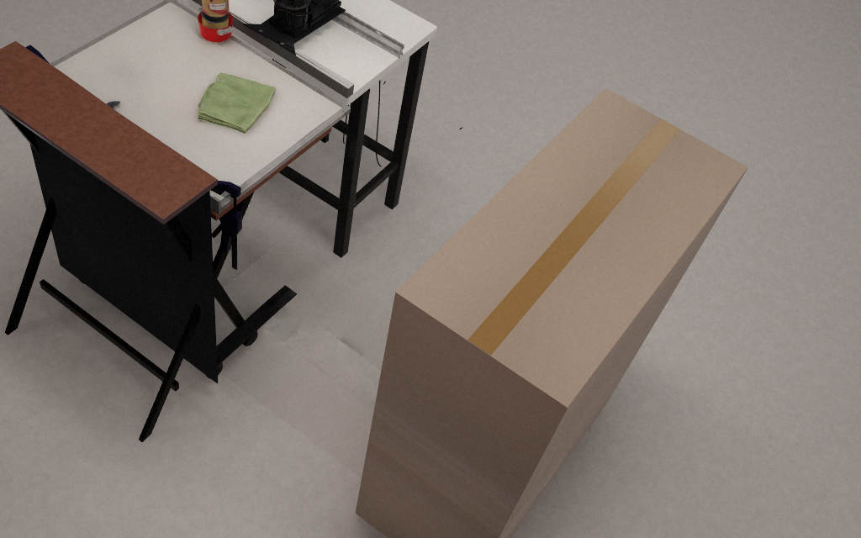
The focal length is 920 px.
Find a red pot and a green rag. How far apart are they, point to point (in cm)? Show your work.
Red pot: at (203, 29), depth ≈ 230.0 cm
Green rag: at (226, 105), depth ≈ 217.6 cm
Difference across the image ≈ 22.8 cm
Depth difference = 230.0 − 217.6 = 12.4 cm
Distance = √(difference across the image² + depth difference²) = √(22.8² + 12.4²) = 26.0 cm
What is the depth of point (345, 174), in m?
2.649
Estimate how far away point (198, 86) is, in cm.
221.9
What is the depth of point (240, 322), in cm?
257.1
